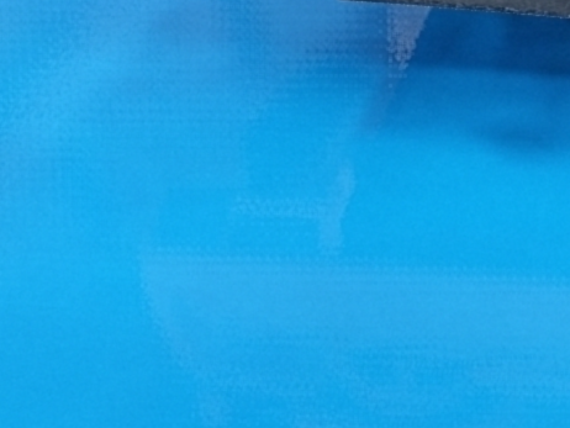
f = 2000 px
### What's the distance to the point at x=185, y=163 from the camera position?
About 60.9 cm

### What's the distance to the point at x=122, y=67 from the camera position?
About 67.9 cm

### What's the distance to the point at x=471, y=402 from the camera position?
About 48.5 cm

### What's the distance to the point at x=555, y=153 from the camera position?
About 60.8 cm

